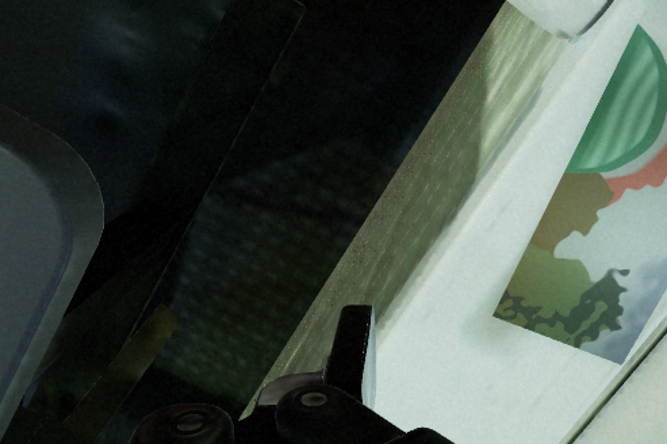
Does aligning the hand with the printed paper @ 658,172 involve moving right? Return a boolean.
true

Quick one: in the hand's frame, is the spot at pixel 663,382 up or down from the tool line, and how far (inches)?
down: 4.2 in

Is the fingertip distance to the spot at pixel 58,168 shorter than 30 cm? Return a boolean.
true

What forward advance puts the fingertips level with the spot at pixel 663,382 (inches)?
6.0 in

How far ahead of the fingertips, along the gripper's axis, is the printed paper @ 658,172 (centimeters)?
17.1 cm

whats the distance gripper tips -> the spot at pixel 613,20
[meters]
0.192 m

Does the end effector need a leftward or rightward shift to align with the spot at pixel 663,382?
right

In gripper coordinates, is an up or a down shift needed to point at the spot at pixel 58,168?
up

